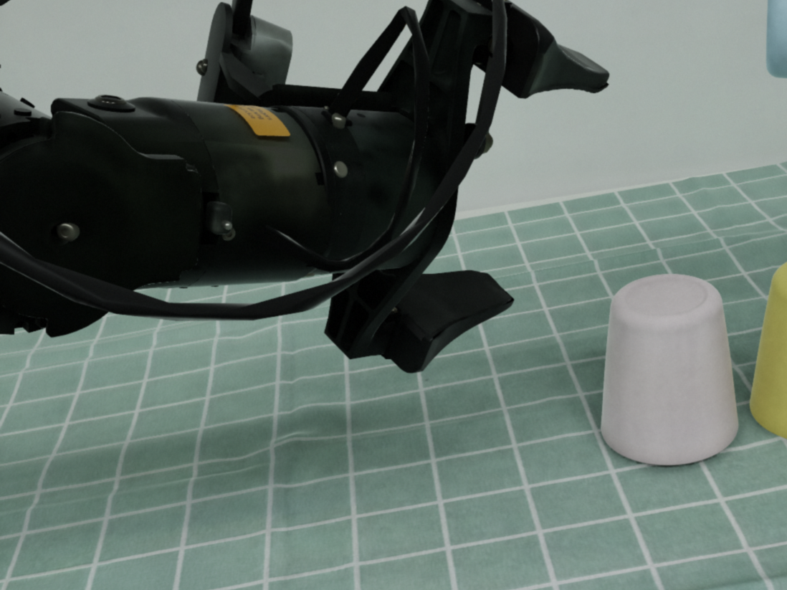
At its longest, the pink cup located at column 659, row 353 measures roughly 10 cm.
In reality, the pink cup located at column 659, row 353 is 7 cm wide.
